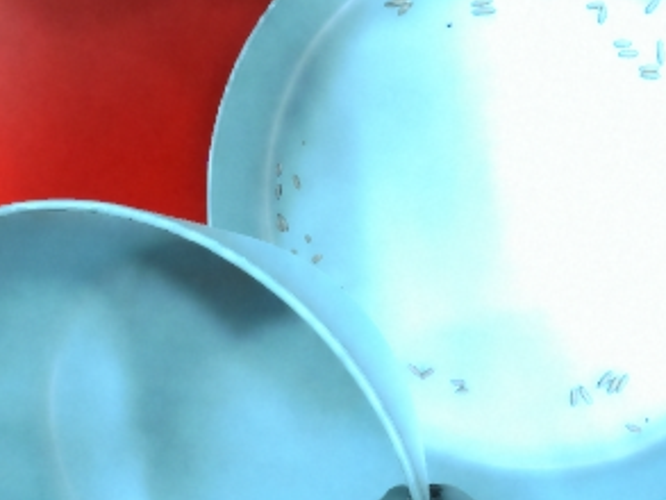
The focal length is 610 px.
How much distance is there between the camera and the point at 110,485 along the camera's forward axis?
168 mm

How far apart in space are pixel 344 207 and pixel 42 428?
0.101m

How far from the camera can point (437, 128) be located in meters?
0.189

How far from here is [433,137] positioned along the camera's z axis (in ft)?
0.624

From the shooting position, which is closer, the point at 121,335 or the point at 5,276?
the point at 5,276

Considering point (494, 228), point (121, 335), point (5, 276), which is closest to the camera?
point (5, 276)

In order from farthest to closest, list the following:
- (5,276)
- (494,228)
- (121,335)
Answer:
(494,228), (121,335), (5,276)

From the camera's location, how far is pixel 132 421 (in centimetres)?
16.3

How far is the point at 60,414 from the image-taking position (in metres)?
0.168

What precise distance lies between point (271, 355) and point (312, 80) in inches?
3.80

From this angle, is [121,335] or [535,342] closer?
[121,335]

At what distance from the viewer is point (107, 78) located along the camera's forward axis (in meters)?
0.232

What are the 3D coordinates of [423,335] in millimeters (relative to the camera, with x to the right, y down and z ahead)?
(31, 28, 201)

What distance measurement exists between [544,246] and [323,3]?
0.336ft

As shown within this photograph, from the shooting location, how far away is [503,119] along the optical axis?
0.596 ft

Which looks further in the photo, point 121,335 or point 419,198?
point 419,198

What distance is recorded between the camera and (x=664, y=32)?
0.528 feet

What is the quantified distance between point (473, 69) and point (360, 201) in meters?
0.056

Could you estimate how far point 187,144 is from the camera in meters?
0.225

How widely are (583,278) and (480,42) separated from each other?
79 millimetres

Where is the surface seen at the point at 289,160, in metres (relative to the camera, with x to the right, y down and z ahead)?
(-0.013, -0.030, 0.208)

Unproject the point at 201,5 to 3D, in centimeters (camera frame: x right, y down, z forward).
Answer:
(-4.4, -8.5, 21.5)

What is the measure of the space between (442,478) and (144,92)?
166mm
